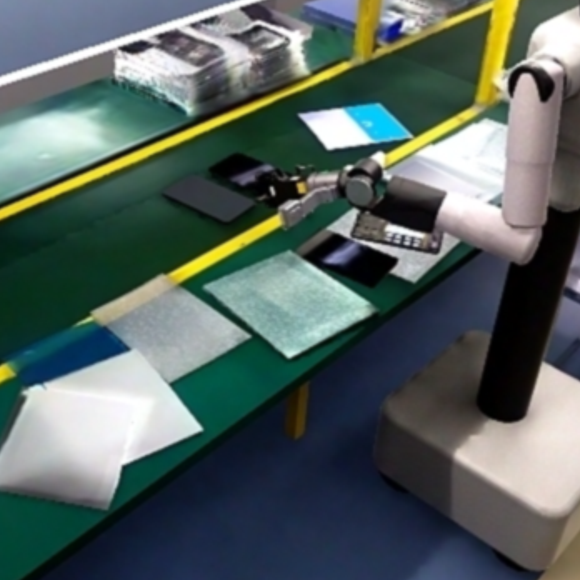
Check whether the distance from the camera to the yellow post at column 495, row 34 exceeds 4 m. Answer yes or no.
No.
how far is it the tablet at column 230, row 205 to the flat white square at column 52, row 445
0.78 m.
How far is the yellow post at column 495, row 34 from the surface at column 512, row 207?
0.91 m.
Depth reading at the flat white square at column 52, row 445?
1.50 m.
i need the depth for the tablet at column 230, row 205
2.10 m.
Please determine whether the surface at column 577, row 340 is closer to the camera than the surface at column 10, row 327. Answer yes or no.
No.
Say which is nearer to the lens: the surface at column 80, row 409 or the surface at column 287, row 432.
The surface at column 80, row 409.
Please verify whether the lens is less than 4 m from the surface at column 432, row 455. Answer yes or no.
Yes.
